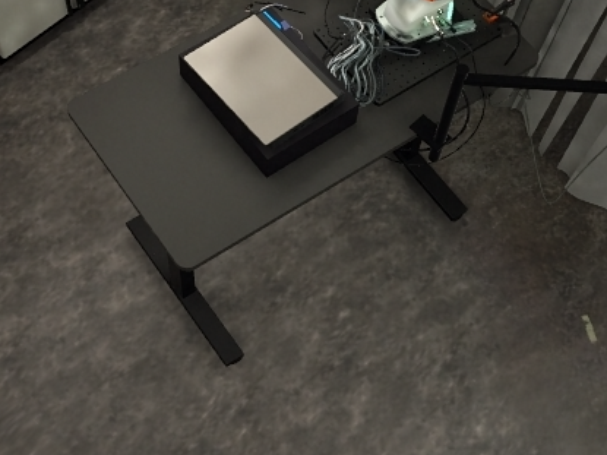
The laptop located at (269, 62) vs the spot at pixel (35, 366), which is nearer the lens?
The laptop located at (269, 62) is in front.
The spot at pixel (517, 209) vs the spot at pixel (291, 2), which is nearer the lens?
The spot at pixel (291, 2) is in front.
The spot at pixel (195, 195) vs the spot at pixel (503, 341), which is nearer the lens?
The spot at pixel (195, 195) is in front.
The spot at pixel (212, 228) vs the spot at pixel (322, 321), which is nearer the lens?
The spot at pixel (212, 228) is in front.
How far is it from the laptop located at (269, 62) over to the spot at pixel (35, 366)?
It's about 4 feet.
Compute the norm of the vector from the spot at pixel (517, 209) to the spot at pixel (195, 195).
5 feet
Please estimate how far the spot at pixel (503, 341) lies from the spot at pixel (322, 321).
It comes to 2 feet.
